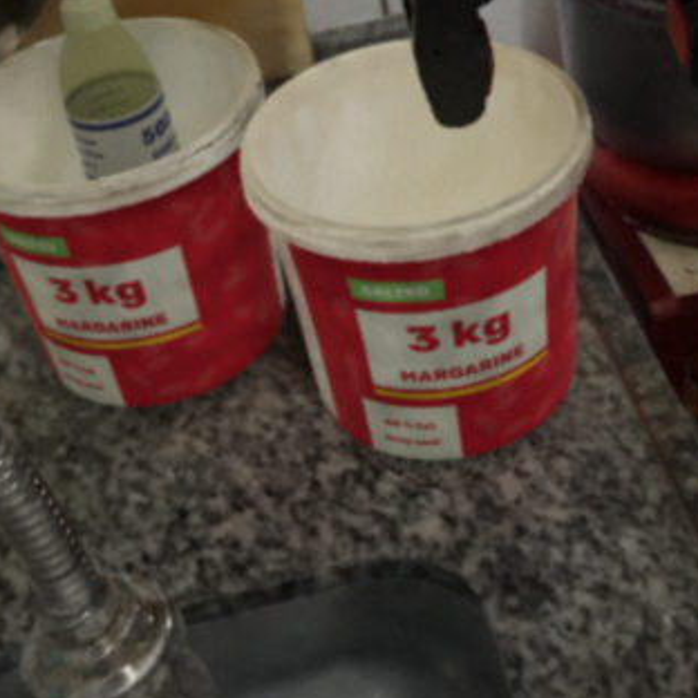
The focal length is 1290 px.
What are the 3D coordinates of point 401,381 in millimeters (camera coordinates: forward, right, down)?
(681, 28, 16)

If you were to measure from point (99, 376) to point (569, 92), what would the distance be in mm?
324

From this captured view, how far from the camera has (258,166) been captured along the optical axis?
2.230 ft

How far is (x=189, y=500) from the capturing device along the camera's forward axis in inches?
28.82

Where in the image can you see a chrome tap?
(146,683)

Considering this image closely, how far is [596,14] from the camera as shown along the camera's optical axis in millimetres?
887

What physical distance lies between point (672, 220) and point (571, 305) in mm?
318

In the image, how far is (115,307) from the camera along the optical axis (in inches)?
28.81

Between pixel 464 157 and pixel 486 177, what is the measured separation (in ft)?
0.060

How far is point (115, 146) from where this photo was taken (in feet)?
2.407

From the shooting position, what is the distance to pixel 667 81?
893 mm

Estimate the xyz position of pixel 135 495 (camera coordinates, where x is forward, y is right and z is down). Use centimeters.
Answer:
(74.1, -11.9, 8.0)

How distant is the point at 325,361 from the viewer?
0.711m

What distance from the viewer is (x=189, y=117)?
2.712 feet

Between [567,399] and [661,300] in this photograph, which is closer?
[567,399]

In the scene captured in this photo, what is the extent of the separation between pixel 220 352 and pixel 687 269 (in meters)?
0.394
